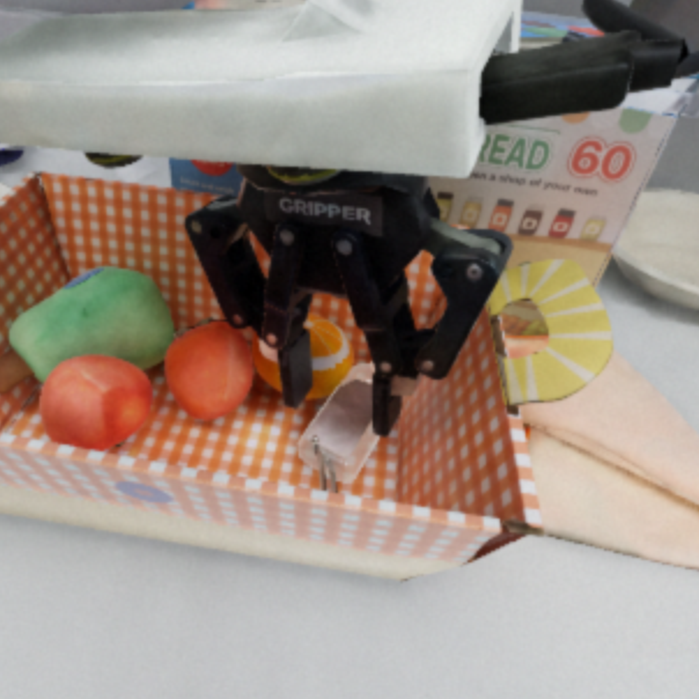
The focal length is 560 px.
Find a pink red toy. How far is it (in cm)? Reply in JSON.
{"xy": [96, 406], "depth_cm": 25.6}
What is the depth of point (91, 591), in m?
0.250
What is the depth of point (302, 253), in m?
0.230
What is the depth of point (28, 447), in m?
0.186
